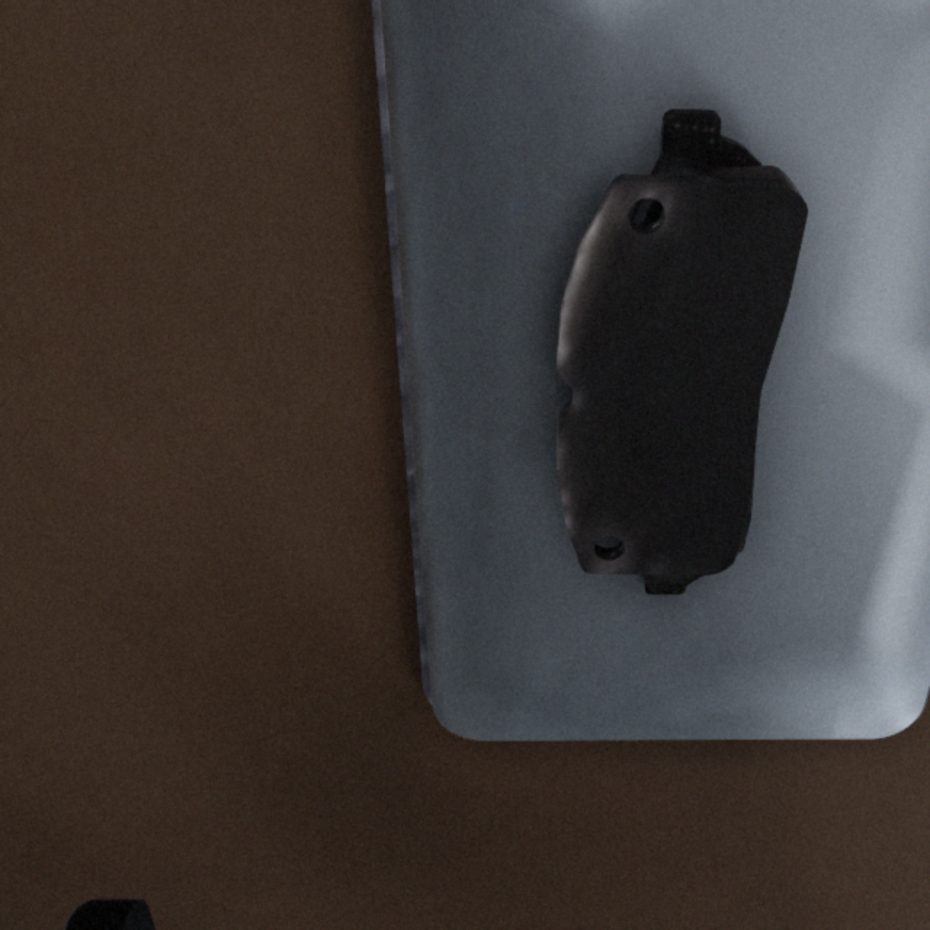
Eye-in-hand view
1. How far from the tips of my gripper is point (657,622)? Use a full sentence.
From the fingertips, the distance to point (657,622) comes to 153 mm.
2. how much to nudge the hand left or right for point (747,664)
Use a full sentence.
The lateral move that lines the hand up with point (747,664) is 56 mm right.
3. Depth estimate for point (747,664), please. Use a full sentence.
The range from the camera to point (747,664) is 285 mm.
